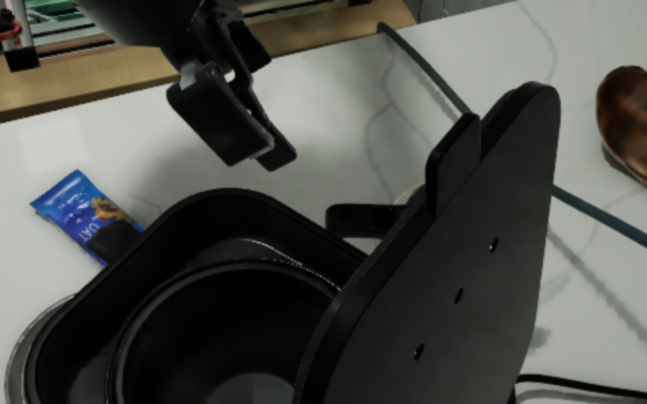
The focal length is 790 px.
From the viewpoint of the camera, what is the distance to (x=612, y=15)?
870mm

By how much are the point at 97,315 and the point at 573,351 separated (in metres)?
0.396

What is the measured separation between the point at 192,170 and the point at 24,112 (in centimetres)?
41.8

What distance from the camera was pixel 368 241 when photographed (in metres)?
0.666

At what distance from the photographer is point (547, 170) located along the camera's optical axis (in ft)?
0.782

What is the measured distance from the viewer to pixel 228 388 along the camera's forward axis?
1.268 feet

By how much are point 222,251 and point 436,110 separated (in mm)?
431

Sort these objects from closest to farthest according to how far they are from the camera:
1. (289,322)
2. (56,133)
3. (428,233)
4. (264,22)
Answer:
(428,233) < (289,322) < (56,133) < (264,22)

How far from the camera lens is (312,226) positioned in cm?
36.0

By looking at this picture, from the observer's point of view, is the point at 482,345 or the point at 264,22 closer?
the point at 482,345

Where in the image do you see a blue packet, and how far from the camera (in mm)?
(116, 226), 651 mm

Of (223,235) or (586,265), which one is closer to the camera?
(223,235)

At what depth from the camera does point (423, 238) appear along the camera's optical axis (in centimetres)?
17.3

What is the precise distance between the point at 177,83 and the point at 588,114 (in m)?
0.492

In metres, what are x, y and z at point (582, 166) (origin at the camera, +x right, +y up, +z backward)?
(0.240, 0.033, -0.727)

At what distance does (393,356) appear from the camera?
7.24 inches

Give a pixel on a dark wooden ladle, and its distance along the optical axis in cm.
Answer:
(630, 112), 73.4 cm

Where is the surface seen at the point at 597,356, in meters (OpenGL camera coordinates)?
(0.212, -0.119, -0.605)

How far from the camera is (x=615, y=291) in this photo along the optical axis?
643 millimetres
